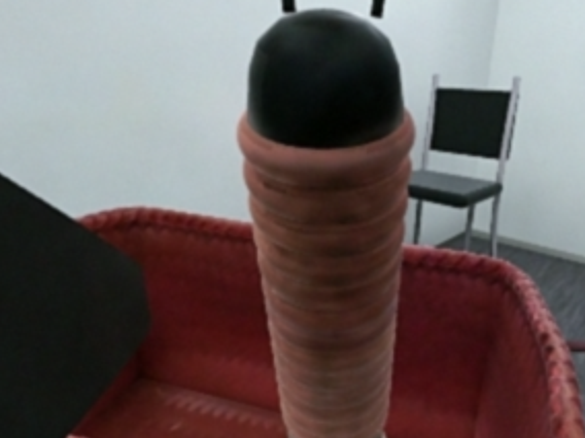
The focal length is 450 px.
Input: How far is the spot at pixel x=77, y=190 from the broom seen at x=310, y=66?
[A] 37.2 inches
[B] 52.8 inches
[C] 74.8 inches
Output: B
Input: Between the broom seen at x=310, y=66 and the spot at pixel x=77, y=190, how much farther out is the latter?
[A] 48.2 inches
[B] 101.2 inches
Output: A
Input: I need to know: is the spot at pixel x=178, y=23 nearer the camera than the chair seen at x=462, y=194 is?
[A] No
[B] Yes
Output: B
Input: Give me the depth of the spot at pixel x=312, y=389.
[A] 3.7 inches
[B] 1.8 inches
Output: A
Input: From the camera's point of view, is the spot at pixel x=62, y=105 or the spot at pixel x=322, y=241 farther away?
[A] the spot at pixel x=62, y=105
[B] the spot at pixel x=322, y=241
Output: A
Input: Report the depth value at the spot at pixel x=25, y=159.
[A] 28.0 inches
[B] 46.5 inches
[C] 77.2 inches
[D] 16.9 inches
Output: B
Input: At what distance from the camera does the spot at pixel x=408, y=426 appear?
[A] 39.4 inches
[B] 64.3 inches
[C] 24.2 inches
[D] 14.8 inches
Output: D
